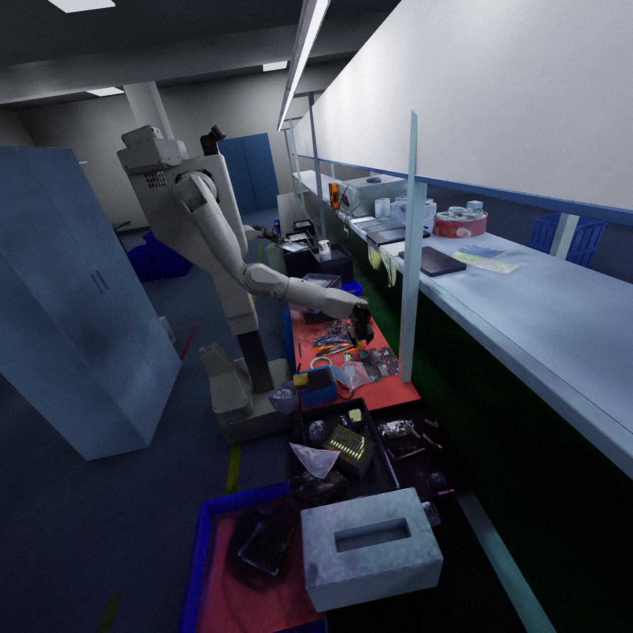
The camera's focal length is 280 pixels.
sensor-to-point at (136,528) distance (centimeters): 149.9
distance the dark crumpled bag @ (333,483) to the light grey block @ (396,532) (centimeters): 16.8
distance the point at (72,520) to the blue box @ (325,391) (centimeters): 173.6
